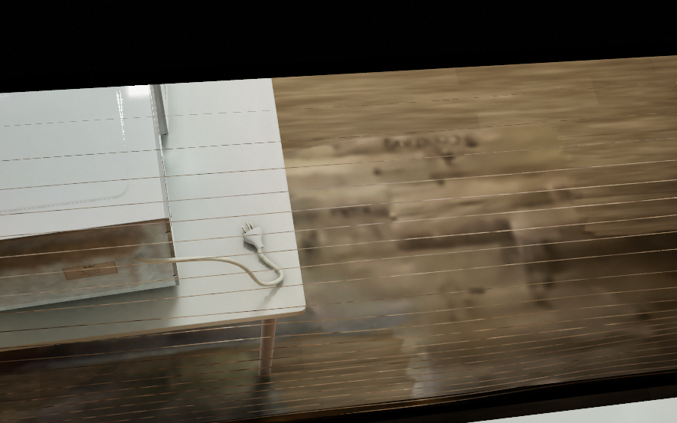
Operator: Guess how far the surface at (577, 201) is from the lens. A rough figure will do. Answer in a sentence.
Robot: The photo places the surface at (577, 201) at a depth of 2.4m.
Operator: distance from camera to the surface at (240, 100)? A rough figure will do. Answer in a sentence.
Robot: The surface at (240, 100) lies at roughly 1.5m from the camera.
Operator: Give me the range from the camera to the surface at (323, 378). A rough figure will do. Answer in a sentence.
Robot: The surface at (323, 378) has a depth from the camera of 2.1m.
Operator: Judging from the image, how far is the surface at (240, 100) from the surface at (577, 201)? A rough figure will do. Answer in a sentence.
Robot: A string stretched from the surface at (240, 100) to the surface at (577, 201) would measure 1.2m.
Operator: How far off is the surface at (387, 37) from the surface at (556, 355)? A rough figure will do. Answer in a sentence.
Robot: The estimated distance from the surface at (387, 37) to the surface at (556, 355) is 1.7m.
